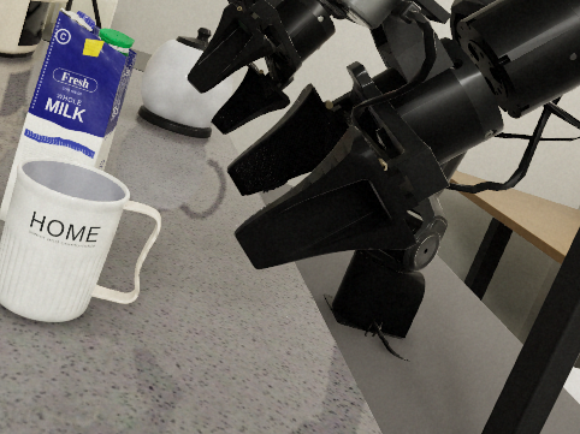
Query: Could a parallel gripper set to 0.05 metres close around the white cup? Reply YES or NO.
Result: NO
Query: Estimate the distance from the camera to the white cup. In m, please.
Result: Approximately 0.445 metres
